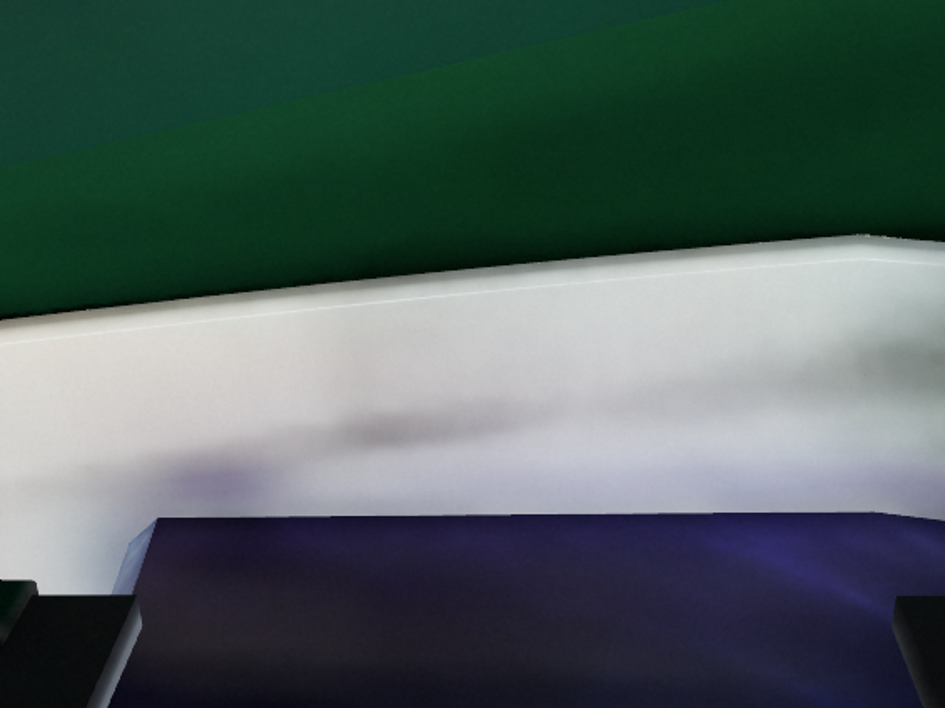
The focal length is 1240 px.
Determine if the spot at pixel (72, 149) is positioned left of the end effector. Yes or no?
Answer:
Yes.
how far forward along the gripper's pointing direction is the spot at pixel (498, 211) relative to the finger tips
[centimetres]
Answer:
4.1 centimetres.
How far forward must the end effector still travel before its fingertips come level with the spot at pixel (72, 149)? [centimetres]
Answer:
3.9 centimetres.
